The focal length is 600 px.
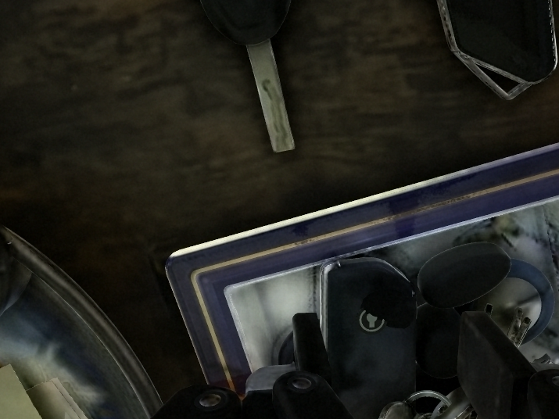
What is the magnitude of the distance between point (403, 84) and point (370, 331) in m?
0.09

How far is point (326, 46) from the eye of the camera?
21.2 cm

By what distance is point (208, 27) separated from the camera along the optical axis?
21.1 centimetres

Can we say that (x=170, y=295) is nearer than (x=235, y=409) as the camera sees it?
No

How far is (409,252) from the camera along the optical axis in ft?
0.76

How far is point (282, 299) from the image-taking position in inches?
9.35

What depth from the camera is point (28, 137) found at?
0.23 m

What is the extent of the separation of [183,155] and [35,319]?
0.09 meters

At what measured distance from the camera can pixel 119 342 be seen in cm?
20.2

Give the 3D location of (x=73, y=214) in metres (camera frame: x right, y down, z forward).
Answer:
(-0.081, 0.002, 0.233)

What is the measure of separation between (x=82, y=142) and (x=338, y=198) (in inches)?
3.92

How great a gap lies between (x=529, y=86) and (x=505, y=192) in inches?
1.53

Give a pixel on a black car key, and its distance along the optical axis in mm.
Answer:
(262, 3), 197 mm

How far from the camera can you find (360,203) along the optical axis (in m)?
0.20

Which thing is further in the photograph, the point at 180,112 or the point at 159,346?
the point at 159,346

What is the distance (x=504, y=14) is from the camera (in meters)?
0.20

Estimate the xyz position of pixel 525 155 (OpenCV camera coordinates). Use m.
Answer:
(0.081, -0.018, 0.197)
